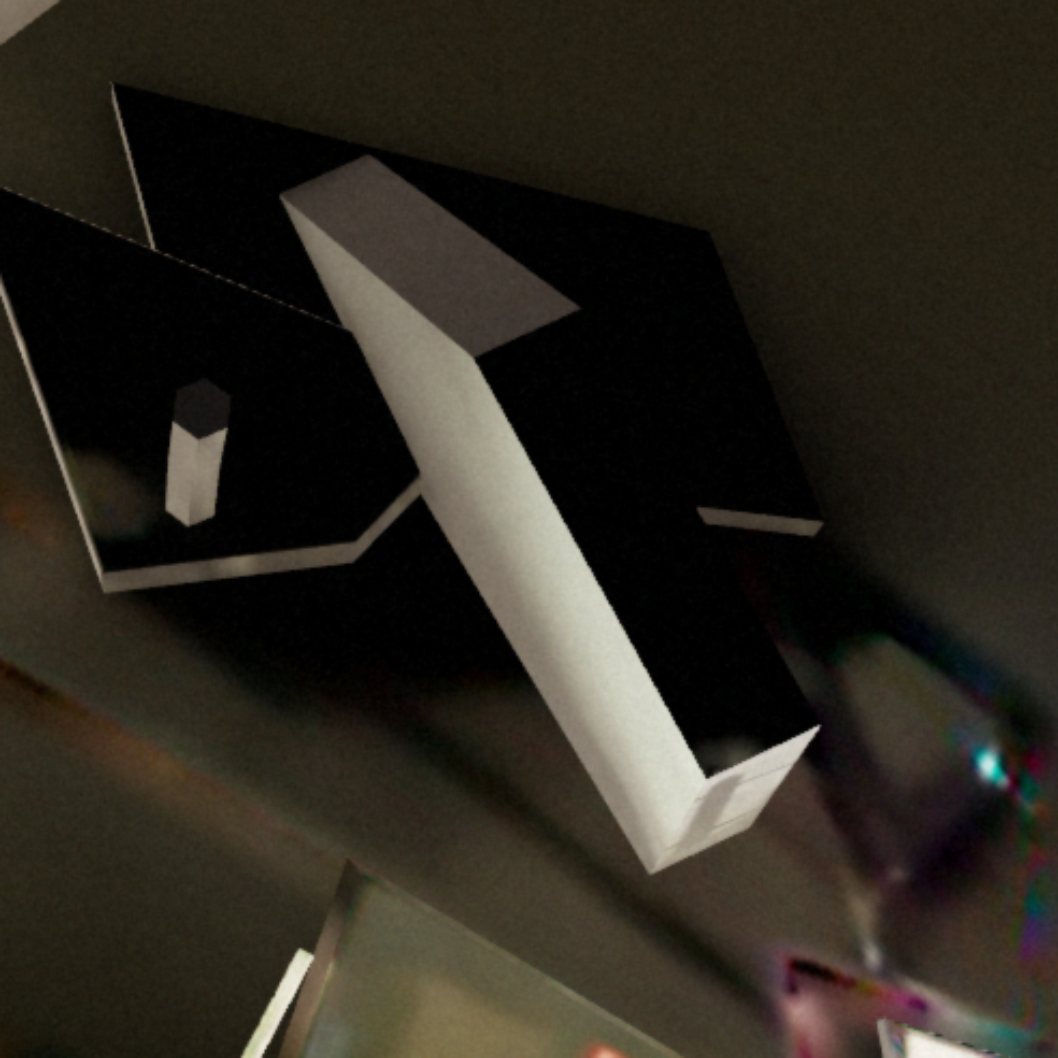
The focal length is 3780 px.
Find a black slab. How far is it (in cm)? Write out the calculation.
Location: (209, 484)
Edges: (41, 406), (308, 313)
Apparent span = √((308 - 41)² + (406 - 313)²) = 283 px
True span ≈ 8.4 cm
Distance = focal length × true span / apparent span = 3780 × 8.4 / 283 = 112.2 cm
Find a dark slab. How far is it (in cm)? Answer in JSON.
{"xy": [566, 461], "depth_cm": 92.5}
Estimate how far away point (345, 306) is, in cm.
111.3
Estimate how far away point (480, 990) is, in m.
1.040
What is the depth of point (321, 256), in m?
1.116
